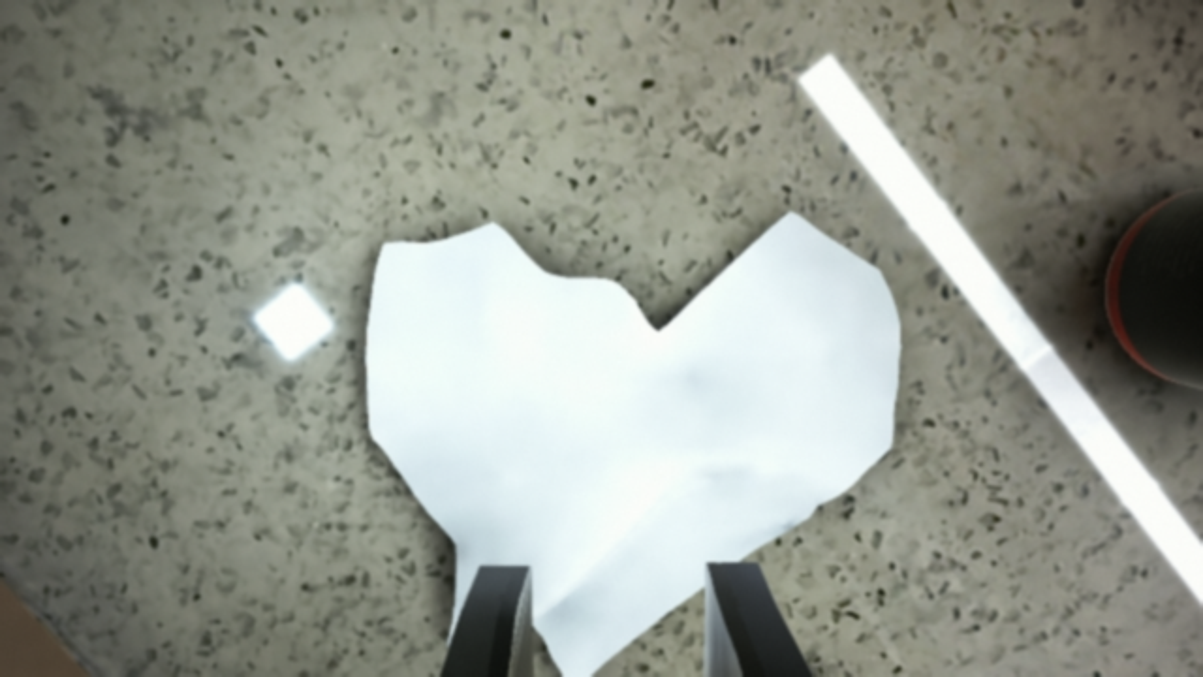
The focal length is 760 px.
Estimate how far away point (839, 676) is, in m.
0.204
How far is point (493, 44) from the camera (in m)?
0.189
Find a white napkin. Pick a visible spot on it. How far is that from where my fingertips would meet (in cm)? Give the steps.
Where the fingertips would meet: pixel (618, 630), depth ≈ 10.9 cm
White napkin: pixel (611, 412), depth ≈ 18.5 cm
Ahead = object depth − fingertip depth = 18.5 − 10.9 = 7.6 cm
Right of the fingertips ≈ 0.0 cm
Down from the fingertips ≈ -2.4 cm
Distance = √(ahead² + right² + down²) = √(7.6² + 0.0² + (-2.4)²) = 8.0 cm
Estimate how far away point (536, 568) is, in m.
0.186
